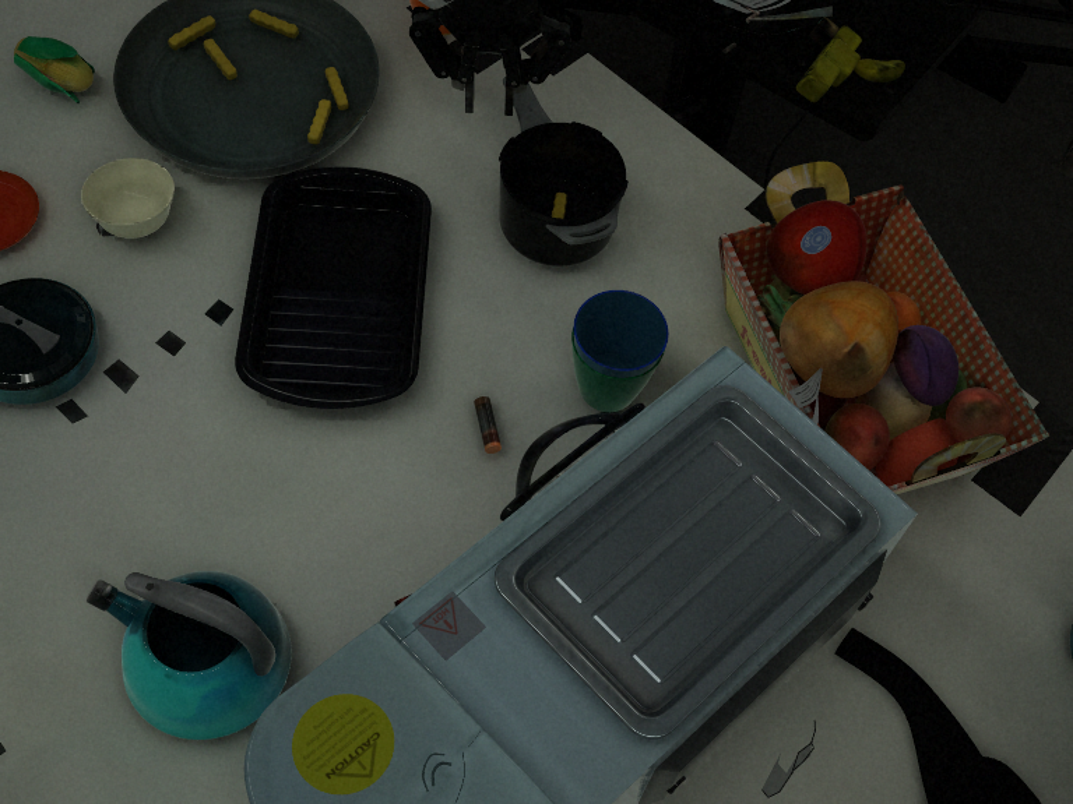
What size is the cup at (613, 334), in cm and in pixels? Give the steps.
Physical span ≈ 7.9 cm
Edge pixels: (574, 334), (669, 334)
Span in the image = 669 − 574 = 95 px
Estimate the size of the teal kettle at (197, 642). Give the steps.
Physical span ≈ 11.8 cm
Edge pixels: (123, 675), (276, 608)
Span in the image = √((276 − 123)² + (675 − 608)²) = 167 px
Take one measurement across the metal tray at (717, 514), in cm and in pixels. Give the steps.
Physical span ≈ 15.0 cm
Edge pixels: (610, 470), (770, 637)
Span in the image = √((770 − 610)² + (637 − 470)²) = 231 px
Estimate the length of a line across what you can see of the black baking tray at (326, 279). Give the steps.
Physical span ≈ 15.4 cm
Edge pixels: (247, 280), (424, 295)
Span in the image = √((424 − 247)² + (295 − 280)²) = 178 px
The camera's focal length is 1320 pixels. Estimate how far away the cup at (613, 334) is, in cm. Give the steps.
Distance from the camera = focal length × physical span / span in the image = 1320 × 7.9 / 95 = 109.8 cm
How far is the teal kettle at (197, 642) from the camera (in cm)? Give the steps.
Distance from the camera = focal length × physical span / span in the image = 1320 × 11.8 / 167 = 93.3 cm
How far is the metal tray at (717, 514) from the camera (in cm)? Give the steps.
Distance from the camera = focal length × physical span / span in the image = 1320 × 15.0 / 231 = 85.7 cm
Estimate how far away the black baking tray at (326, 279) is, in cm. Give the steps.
Distance from the camera = focal length × physical span / span in the image = 1320 × 15.4 / 178 = 114.2 cm
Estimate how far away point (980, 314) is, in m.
2.183
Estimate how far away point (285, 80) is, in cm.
129.6
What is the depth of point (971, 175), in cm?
234.0
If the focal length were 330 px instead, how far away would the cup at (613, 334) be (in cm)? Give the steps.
Distance from the camera = focal length × physical span / span in the image = 330 × 7.9 / 95 = 27.4 cm
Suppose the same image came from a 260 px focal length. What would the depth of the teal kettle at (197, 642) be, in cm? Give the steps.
Distance from the camera = focal length × physical span / span in the image = 260 × 11.8 / 167 = 18.4 cm
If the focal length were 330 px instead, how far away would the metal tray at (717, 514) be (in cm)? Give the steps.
Distance from the camera = focal length × physical span / span in the image = 330 × 15.0 / 231 = 21.4 cm
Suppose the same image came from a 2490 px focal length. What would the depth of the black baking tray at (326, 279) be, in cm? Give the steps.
Distance from the camera = focal length × physical span / span in the image = 2490 × 15.4 / 178 = 215.4 cm
